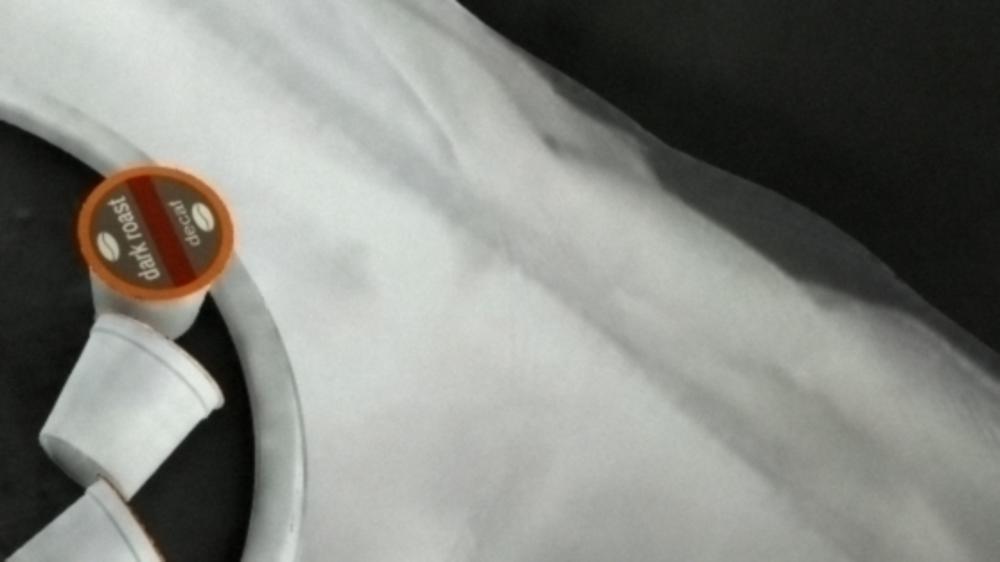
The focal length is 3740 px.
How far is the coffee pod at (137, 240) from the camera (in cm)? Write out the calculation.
True size ≈ 4.9 cm
Edge pixels: (79, 219), (220, 271)
Size in pixels = √((220 − 79)² + (271 − 219)²) = 150 px
Distance = focal length × true size ÷ size in pixels = 3740 × 4.9 ÷ 150 = 122.2 cm
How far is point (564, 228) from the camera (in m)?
1.440
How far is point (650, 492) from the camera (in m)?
1.406
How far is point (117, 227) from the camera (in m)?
1.205
